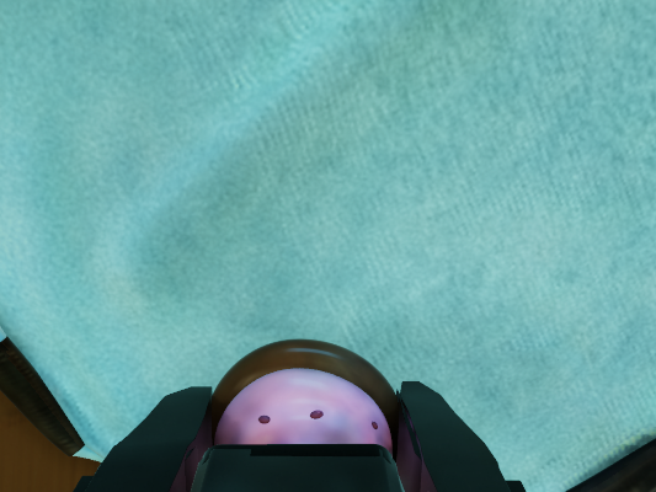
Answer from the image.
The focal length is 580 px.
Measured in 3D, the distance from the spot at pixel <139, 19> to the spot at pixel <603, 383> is 19.7 cm.
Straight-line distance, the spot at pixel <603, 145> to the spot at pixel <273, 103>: 10.4 cm.
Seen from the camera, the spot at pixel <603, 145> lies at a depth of 18.4 cm.
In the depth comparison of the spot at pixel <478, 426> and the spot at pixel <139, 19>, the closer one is the spot at pixel <139, 19>.
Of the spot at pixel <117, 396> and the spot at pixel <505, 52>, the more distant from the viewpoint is the spot at pixel <117, 396>.
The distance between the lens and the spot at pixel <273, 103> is 17.4 cm.
